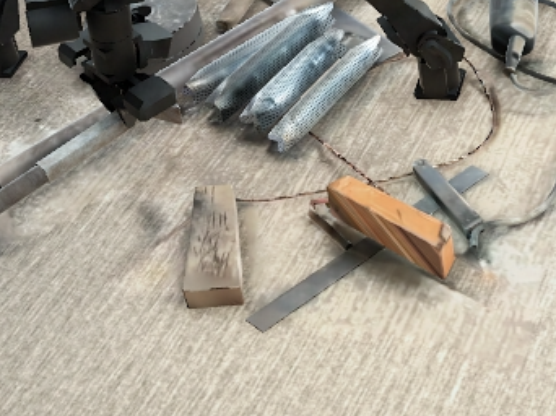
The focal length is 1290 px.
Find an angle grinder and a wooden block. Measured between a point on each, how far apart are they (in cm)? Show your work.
Angle grinder: pixel (508, 13), depth ~ 184.8 cm
Wooden block: pixel (212, 207), depth ~ 168.4 cm
Gap across the image ~ 49.1 cm
Depth gap = 184.8 - 168.4 = 16.4 cm
Total distance = sqrt(gap across the image**2 + depth gap**2) = sqrt(49.1**2 + 16.4**2) = 51.8 cm
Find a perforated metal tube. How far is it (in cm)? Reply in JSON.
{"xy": [257, 75], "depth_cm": 187.9}
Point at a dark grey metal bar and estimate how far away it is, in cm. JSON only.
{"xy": [262, 317], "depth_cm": 155.1}
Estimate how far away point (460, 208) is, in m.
1.62
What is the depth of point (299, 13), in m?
1.98
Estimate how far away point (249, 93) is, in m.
1.87
